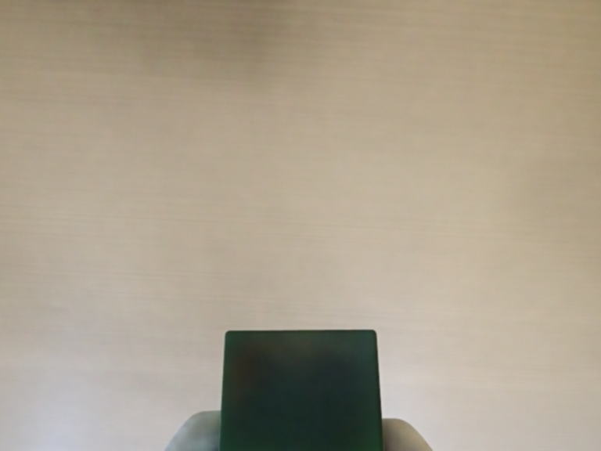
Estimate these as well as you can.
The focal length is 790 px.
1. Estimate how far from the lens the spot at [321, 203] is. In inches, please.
6.7
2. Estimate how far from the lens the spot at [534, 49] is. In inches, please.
5.3
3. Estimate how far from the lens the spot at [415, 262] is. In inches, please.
7.5
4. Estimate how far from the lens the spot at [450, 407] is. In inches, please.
10.6
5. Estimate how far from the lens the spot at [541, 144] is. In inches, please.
6.1
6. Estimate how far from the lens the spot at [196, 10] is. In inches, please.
4.9
